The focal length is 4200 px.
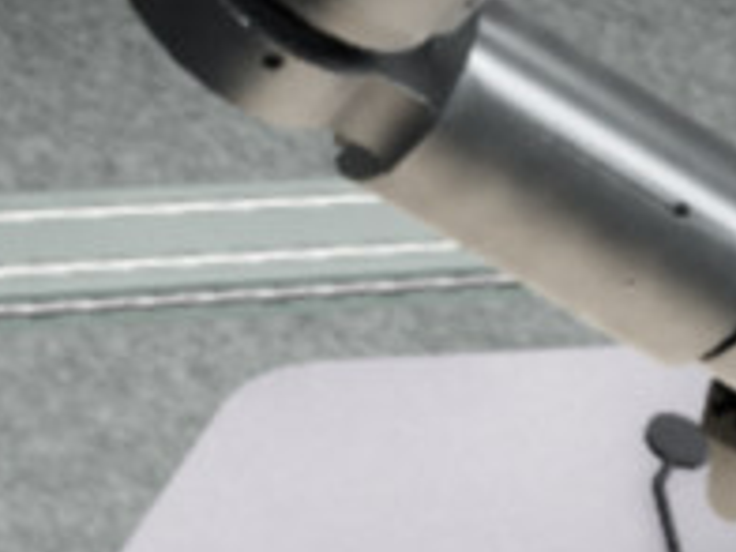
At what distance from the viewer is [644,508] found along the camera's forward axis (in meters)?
1.621

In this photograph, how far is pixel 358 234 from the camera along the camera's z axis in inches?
90.79

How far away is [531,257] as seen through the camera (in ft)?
2.946

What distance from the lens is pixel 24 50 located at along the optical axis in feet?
7.732

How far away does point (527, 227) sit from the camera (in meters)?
0.891

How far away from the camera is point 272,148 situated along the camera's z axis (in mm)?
2368

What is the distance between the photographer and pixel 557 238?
89.3 centimetres
